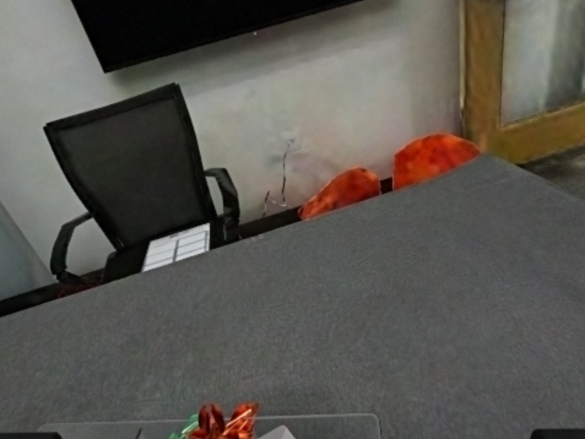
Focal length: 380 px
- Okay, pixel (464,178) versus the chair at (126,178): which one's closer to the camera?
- pixel (464,178)
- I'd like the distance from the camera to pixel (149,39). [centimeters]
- approx. 141.5 cm
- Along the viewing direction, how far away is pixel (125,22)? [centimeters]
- approx. 137.2 cm
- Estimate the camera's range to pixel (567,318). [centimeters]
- approx. 41.1 cm
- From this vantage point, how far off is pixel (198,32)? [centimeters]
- approx. 144.4 cm
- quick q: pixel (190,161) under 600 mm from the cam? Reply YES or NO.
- NO
